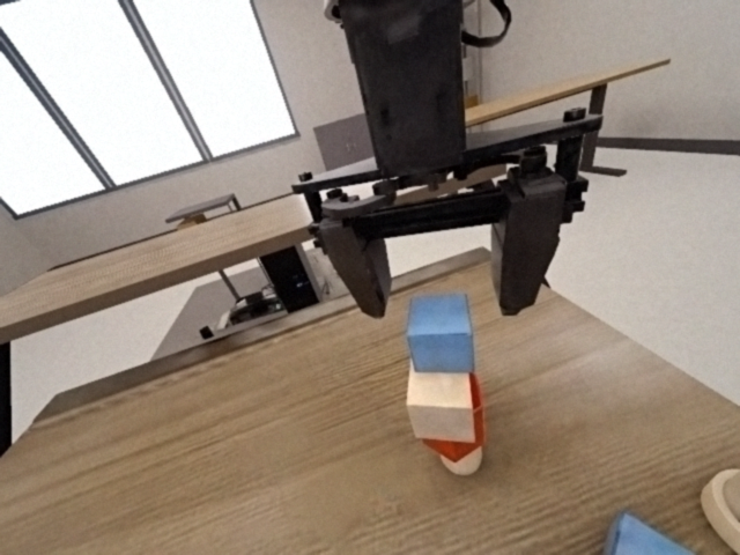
The spot at column 601, row 495 has a depth from the camera of 15.6 cm.
The direct distance between the wooden ring near column 730, row 530 and the blue cube near column 451, row 327 works out to 16.5 cm.
The range offset of the spot at column 158, row 368 beyond the blue cube near column 451, row 327 is 23.4 cm.
A straight line from the spot at column 263, row 464 to the spot at column 354, row 465 would be 7.8 cm long.
The camera sees the spot at column 263, row 464 at a depth of 21.8 cm.
